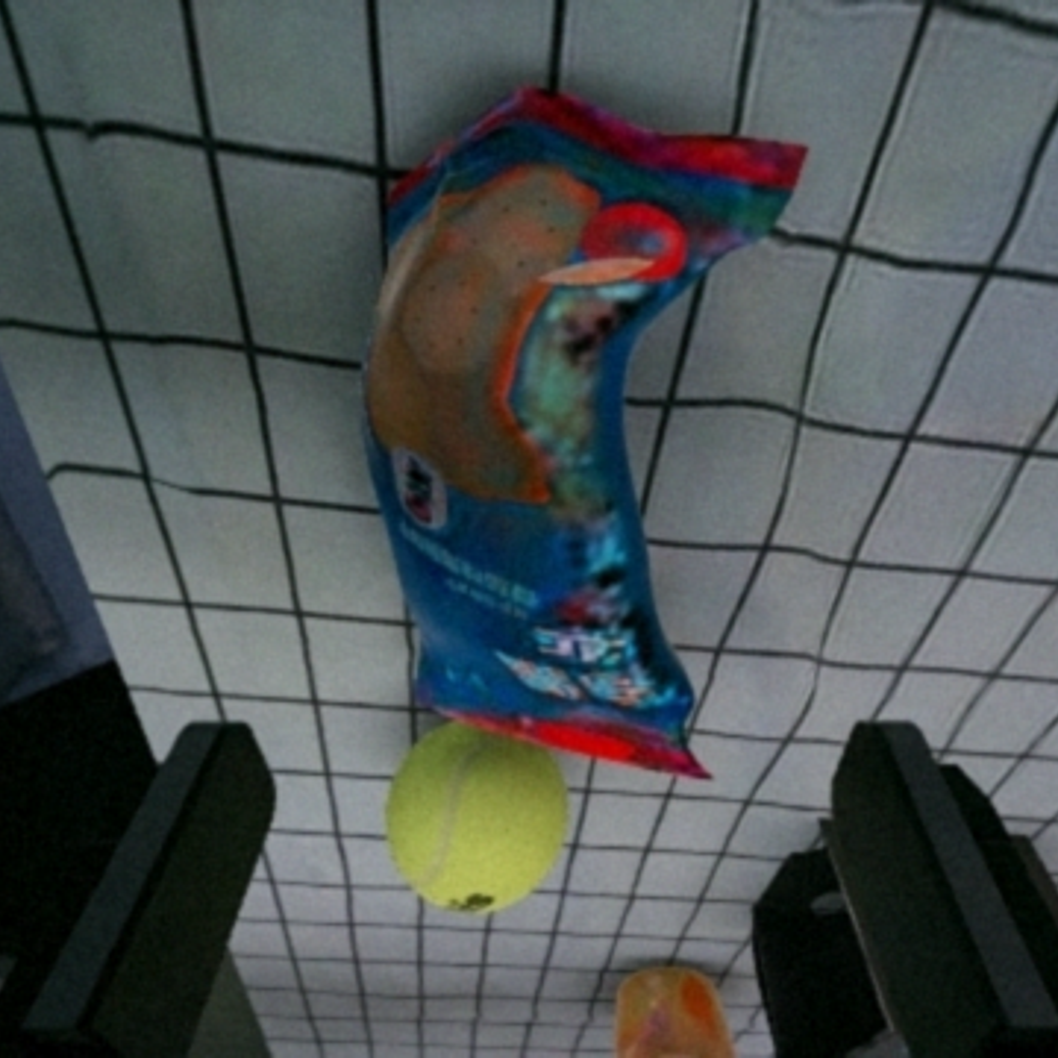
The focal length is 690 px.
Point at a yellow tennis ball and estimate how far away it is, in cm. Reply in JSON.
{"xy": [498, 803], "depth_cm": 23.0}
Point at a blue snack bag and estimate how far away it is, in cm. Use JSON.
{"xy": [577, 271], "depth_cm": 12.9}
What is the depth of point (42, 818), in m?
0.457
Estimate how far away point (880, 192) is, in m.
0.163
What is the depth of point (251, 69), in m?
0.148
